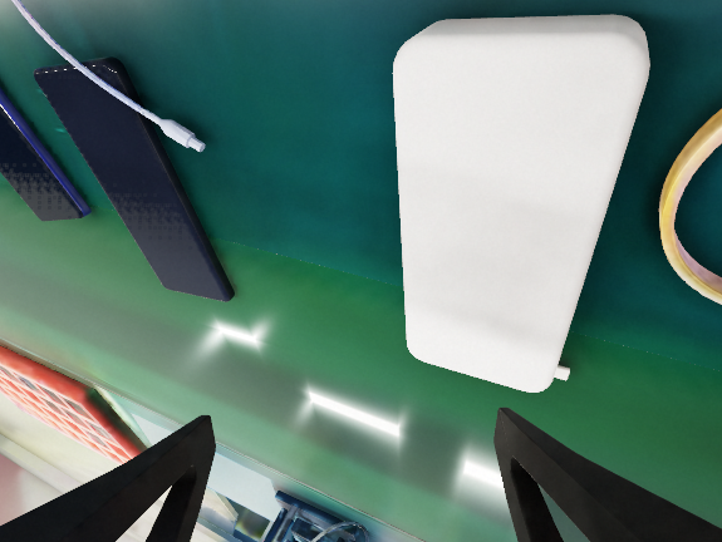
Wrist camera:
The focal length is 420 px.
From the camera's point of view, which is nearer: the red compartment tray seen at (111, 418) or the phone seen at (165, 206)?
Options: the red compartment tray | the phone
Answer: the phone
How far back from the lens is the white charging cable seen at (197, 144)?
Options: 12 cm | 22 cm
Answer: 22 cm
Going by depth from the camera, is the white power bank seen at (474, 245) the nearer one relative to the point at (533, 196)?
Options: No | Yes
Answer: No
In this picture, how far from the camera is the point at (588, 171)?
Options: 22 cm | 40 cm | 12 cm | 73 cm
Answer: 12 cm
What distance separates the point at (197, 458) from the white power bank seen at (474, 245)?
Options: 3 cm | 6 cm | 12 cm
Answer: 12 cm
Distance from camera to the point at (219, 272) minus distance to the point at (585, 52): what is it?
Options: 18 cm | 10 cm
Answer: 18 cm
